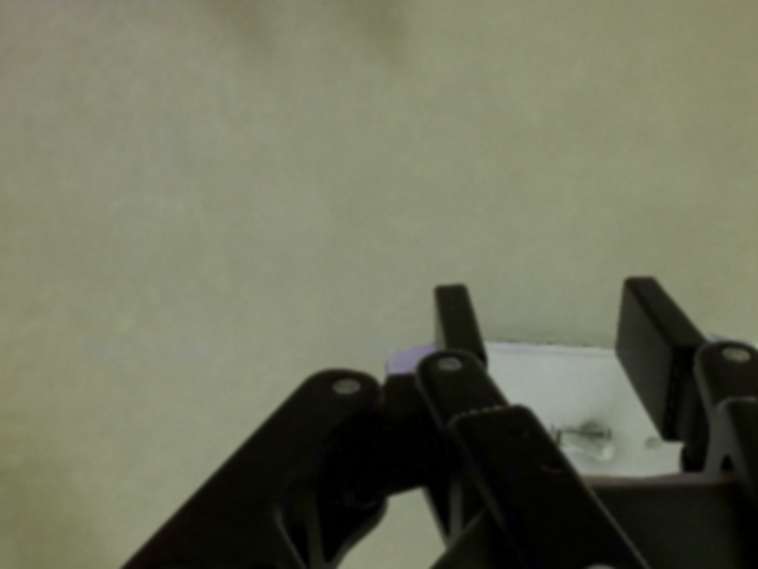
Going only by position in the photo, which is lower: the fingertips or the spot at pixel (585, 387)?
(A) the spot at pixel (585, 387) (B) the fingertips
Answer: (A) the spot at pixel (585, 387)
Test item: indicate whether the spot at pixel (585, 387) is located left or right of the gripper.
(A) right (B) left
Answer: (A) right
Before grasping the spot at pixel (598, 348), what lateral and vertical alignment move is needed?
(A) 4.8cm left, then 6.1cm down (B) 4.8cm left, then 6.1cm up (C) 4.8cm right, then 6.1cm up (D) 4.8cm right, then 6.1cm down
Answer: (D) 4.8cm right, then 6.1cm down
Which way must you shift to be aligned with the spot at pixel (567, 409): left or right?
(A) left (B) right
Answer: (B) right
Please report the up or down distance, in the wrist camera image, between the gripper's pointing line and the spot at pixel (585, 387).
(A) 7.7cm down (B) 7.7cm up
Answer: (A) 7.7cm down
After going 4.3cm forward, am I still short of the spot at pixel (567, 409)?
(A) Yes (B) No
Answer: (A) Yes
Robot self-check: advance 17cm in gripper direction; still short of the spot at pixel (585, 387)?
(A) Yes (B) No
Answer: (B) No
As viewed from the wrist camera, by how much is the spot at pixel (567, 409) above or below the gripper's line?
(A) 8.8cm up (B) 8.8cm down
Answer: (B) 8.8cm down
